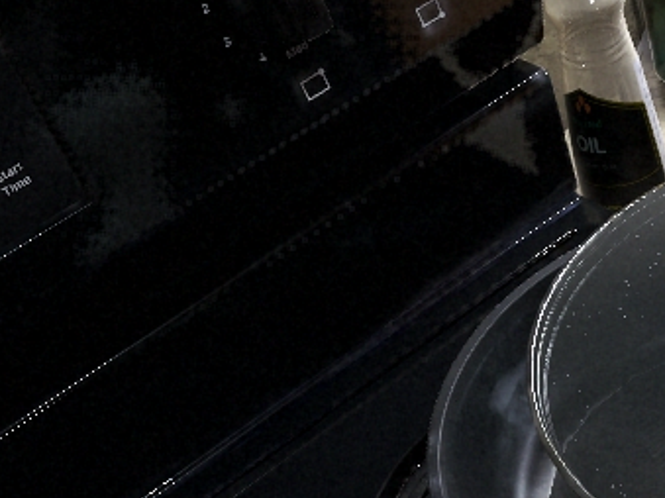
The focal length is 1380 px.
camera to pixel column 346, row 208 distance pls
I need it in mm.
The estimated depth of pixel column 346, row 208 from the camera is 721 millimeters.
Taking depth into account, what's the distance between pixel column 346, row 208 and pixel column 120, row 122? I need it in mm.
The straight-line distance between pixel column 346, row 208 and pixel column 120, row 122 is 139 millimeters.
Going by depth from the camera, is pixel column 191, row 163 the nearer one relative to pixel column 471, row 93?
Yes.
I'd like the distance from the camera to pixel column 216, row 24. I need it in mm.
Seen from the camera, pixel column 216, row 24 lies at a depth of 646 millimeters.
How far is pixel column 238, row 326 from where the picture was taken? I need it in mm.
From the lens, pixel column 238, row 326 is about 708 millimeters away.
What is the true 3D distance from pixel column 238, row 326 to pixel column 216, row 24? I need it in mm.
In the real scene, pixel column 238, row 326 and pixel column 216, row 24 are separated by 156 millimeters, point to point.
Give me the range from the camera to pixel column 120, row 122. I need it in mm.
The camera depth at pixel column 120, row 122 is 633 millimeters.
